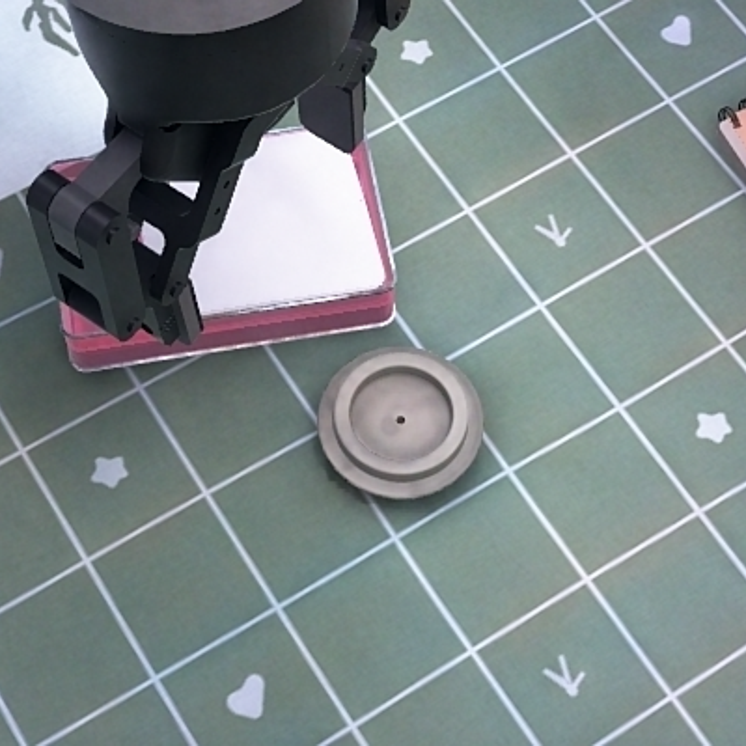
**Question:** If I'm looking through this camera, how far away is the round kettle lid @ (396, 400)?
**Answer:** around 61 cm

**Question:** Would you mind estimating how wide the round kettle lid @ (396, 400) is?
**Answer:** around 6 cm

